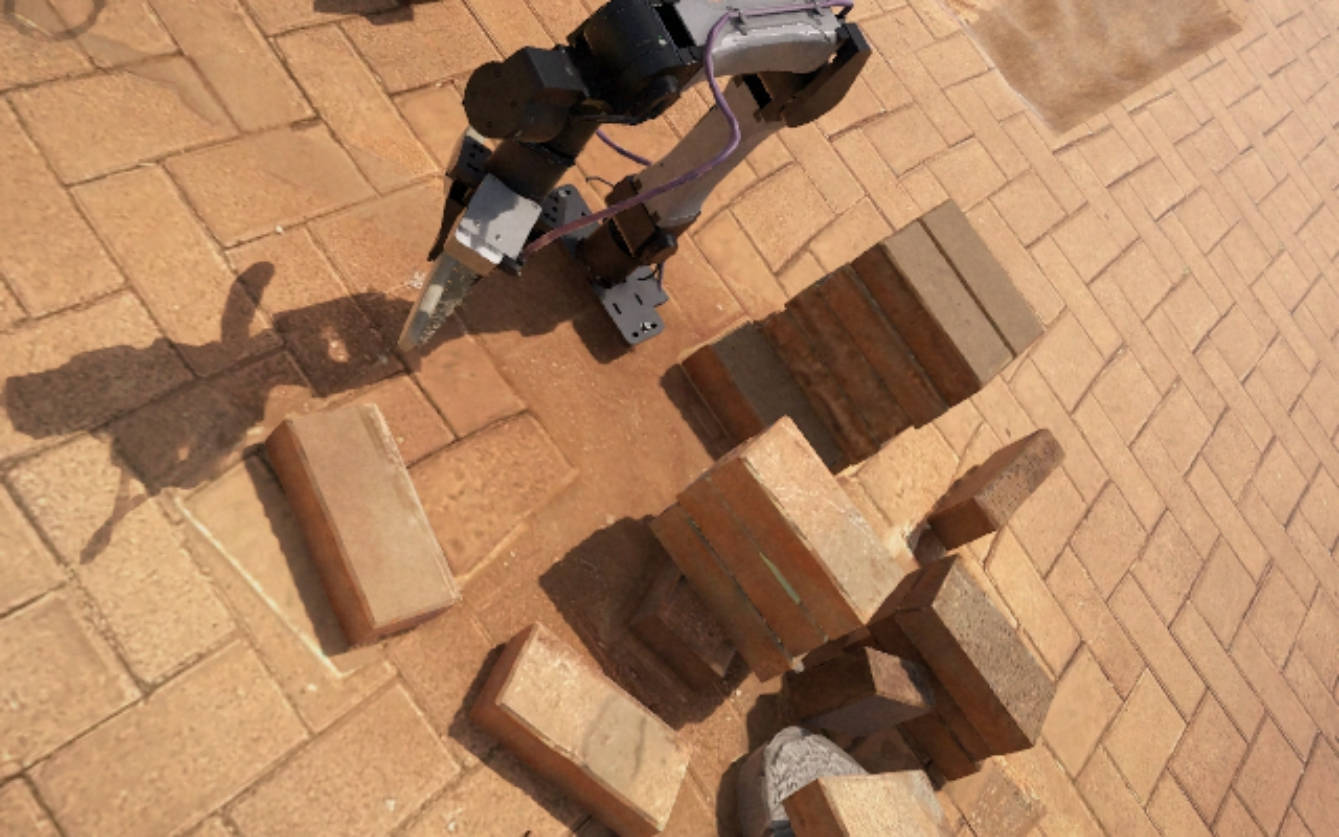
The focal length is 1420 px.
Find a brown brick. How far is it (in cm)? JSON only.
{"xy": [957, 599], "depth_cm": 150.2}
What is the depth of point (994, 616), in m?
1.54
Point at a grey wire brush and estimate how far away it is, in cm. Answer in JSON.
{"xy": [419, 323], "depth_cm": 114.1}
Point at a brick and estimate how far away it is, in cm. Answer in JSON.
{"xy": [1024, 459], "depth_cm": 181.7}
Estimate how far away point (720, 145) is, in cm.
135.7
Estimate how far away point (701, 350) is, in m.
1.62
